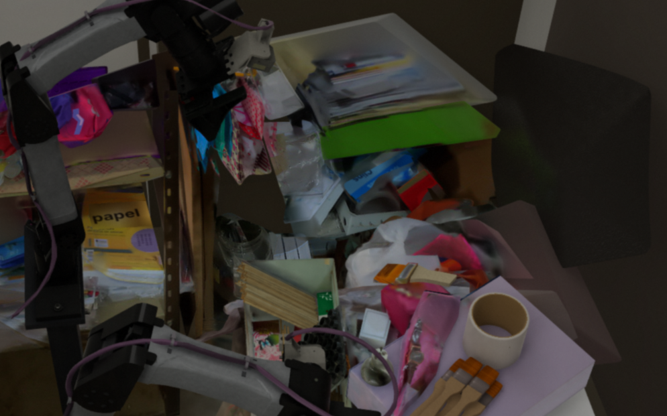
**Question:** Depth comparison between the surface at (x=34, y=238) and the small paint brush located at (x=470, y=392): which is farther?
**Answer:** the surface at (x=34, y=238)

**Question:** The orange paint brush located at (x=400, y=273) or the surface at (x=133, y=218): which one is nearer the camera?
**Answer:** the orange paint brush located at (x=400, y=273)

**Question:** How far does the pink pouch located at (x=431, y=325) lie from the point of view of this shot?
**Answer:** ~1.78 m

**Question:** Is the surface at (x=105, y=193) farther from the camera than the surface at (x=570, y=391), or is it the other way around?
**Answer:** the surface at (x=105, y=193)

